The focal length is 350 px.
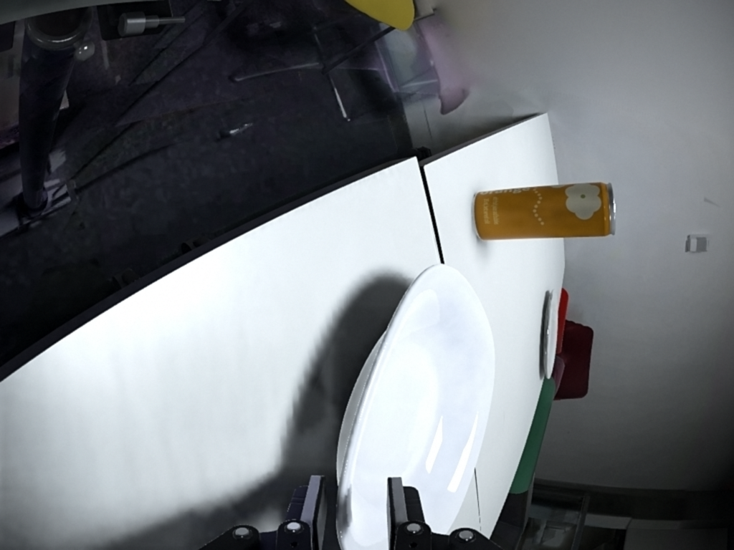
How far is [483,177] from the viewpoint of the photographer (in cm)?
41.5

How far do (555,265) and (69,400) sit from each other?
1344 mm

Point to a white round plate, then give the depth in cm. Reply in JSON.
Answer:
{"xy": [546, 340], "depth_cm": 81.6}

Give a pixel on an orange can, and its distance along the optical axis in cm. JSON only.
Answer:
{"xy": [507, 223], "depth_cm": 35.2}

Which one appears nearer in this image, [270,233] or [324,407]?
[270,233]

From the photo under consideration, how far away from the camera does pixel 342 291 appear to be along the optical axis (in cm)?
19.7

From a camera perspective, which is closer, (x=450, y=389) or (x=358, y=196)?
(x=358, y=196)

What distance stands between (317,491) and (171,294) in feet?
0.330

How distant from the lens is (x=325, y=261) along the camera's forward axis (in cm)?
18.6

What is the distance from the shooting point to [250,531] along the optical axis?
0.098 m

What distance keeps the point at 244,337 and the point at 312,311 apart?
43 mm

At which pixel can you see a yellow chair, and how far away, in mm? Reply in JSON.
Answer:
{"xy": [400, 13], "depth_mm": 879}

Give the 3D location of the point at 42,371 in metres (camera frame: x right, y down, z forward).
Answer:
(-0.102, 0.030, 0.075)

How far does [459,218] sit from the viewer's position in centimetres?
34.2

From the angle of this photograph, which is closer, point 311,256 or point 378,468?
point 311,256

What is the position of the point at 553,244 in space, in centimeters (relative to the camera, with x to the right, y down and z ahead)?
(65.2, -10.6, 111.3)

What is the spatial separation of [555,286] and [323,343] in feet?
3.891

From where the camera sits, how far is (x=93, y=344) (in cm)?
9.1

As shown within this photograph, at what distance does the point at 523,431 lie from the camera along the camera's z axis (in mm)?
730

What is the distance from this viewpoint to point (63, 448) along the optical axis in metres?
0.076
